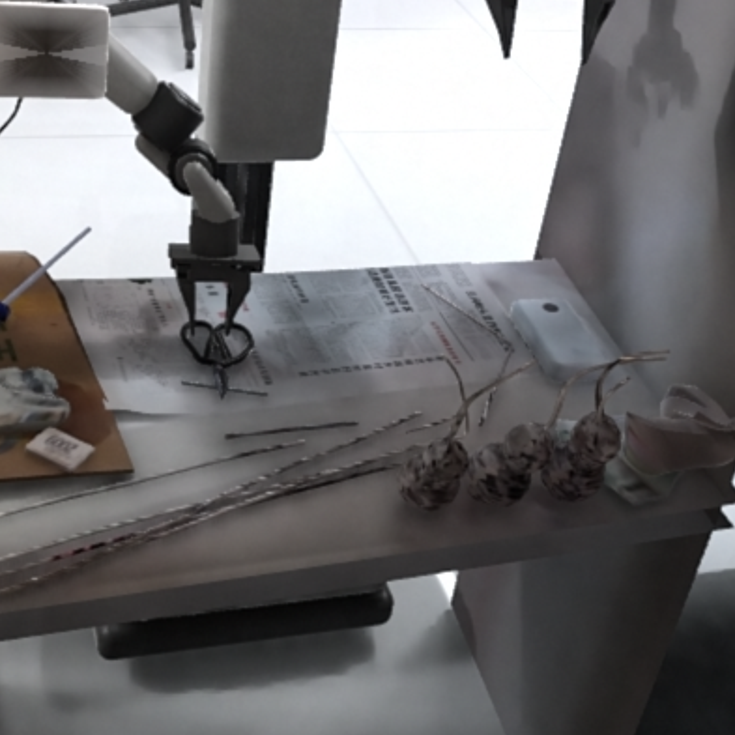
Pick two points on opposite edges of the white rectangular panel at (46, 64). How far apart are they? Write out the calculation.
Real size: about 8.6 cm
Edge pixels: (46, 3), (46, 99)
Size in pixels = 99 - 3 = 96 px
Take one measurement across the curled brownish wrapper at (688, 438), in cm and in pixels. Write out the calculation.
Real size: about 8.9 cm
Edge pixels: (684, 469), (696, 387)
Size in pixels = sqrt((696 - 684)^2 + (469 - 387)^2) = 83 px
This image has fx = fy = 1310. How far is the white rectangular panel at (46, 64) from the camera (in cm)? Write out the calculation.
Distance from the camera = focal length * real size / size in pixels = 1310 * 8.6 / 96 = 117.4 cm
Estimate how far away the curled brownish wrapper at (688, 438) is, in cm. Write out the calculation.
Distance from the camera = focal length * real size / size in pixels = 1310 * 8.9 / 83 = 140.5 cm
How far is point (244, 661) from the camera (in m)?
2.148
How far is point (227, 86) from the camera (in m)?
1.704
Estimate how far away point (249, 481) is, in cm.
135.0
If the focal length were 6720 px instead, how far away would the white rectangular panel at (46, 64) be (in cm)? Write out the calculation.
Distance from the camera = focal length * real size / size in pixels = 6720 * 8.6 / 96 = 602.0 cm
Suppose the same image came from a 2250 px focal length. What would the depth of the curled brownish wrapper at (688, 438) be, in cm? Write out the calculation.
Distance from the camera = focal length * real size / size in pixels = 2250 * 8.9 / 83 = 241.3 cm
